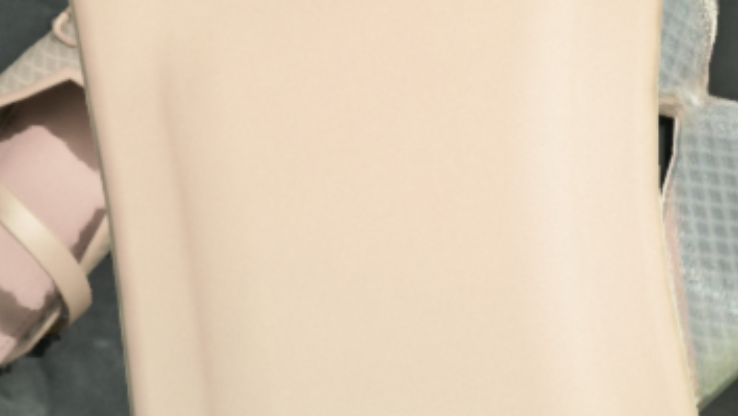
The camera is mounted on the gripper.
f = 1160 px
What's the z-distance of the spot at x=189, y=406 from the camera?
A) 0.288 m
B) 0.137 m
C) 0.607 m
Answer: B
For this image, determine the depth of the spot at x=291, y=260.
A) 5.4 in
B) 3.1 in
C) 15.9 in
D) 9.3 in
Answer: A
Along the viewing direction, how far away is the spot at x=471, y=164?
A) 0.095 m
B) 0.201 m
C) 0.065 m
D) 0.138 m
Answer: D
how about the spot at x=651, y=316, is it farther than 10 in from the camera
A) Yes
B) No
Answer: B
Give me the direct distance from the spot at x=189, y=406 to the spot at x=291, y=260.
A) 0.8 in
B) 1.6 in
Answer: A
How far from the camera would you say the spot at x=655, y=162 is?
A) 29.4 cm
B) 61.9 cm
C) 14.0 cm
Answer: C
